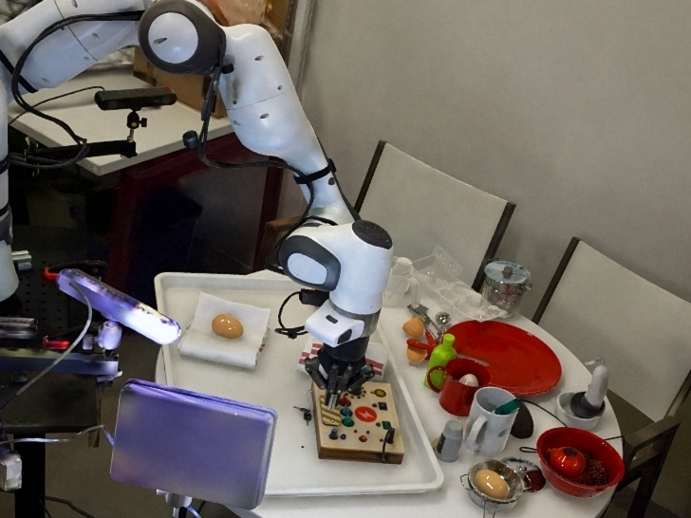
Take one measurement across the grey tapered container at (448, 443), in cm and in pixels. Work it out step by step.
True size ≈ 7.8 cm
Endpoints: (445, 461), (453, 420)
Size in the image = √((453 - 445)² + (461 - 420)²) = 42 px
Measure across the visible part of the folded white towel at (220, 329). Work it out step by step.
True size ≈ 15.1 cm
Endpoints: (190, 322), (265, 341)
Size in the image = √((265 - 190)² + (341 - 322)²) = 77 px
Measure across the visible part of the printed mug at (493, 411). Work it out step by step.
True size ≈ 12.5 cm
Endpoints: (481, 453), (500, 388)
Size in the image = √((500 - 481)² + (453 - 388)²) = 68 px
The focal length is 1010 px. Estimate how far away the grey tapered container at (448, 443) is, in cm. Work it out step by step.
Depth = focal length · true size / size in the image = 1010 · 7.8 / 42 = 187.6 cm
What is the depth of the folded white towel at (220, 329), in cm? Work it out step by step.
Depth = focal length · true size / size in the image = 1010 · 15.1 / 77 = 198.1 cm
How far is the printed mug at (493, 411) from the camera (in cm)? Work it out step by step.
Depth = focal length · true size / size in the image = 1010 · 12.5 / 68 = 185.7 cm
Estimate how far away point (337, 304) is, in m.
1.62
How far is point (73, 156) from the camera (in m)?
2.06
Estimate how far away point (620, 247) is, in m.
2.63
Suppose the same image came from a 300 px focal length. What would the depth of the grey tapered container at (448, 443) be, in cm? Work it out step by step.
Depth = focal length · true size / size in the image = 300 · 7.8 / 42 = 55.7 cm
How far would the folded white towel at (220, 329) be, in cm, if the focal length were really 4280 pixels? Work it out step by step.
Depth = focal length · true size / size in the image = 4280 · 15.1 / 77 = 839.3 cm
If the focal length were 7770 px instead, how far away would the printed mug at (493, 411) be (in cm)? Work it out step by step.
Depth = focal length · true size / size in the image = 7770 · 12.5 / 68 = 1428.3 cm
